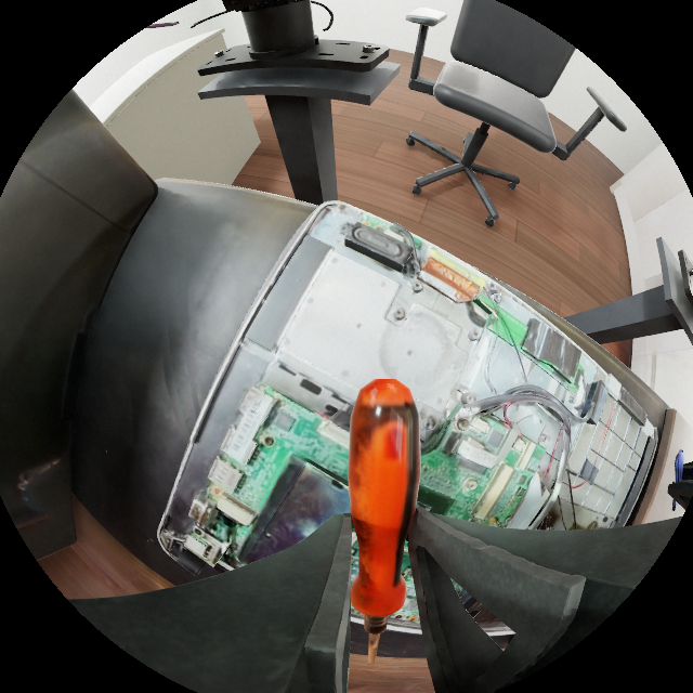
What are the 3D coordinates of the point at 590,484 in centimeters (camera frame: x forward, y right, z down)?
(10.6, 17.3, 9.8)

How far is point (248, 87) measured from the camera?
156mm

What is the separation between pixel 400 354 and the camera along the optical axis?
11.8 cm

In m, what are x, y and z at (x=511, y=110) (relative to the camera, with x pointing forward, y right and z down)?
(0.461, 0.529, -0.754)

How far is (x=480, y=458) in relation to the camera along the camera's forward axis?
0.101 m

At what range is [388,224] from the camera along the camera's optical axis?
0.124 meters

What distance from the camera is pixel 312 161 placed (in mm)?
293

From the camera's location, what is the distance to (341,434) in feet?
0.339

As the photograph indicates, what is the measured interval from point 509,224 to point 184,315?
1.305 m

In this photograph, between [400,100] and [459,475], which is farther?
[400,100]

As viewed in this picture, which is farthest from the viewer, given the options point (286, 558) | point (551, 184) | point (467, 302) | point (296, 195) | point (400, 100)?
point (400, 100)

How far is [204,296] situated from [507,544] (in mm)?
163

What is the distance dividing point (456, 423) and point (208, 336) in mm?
135

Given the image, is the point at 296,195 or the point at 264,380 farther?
the point at 296,195

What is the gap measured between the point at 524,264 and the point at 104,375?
1.311 metres

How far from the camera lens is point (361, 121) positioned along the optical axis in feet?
3.385

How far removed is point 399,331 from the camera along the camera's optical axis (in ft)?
0.390
